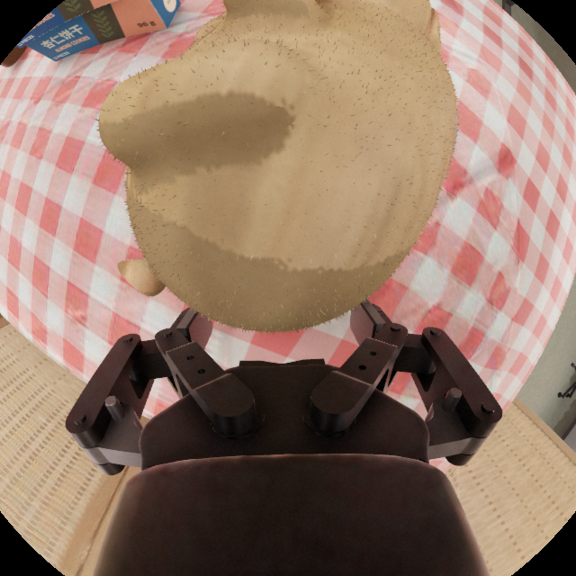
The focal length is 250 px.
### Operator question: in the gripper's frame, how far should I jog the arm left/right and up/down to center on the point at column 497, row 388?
284 millimetres right, 142 millimetres down

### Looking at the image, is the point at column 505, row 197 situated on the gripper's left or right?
right

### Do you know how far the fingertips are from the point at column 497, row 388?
around 318 millimetres

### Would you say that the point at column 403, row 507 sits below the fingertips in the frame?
yes

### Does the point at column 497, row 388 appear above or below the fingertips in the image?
below

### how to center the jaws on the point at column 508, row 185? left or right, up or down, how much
227 millimetres right, 102 millimetres up

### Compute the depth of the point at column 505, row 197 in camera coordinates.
around 172 millimetres

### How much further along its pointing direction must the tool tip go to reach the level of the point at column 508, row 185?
around 47 millimetres

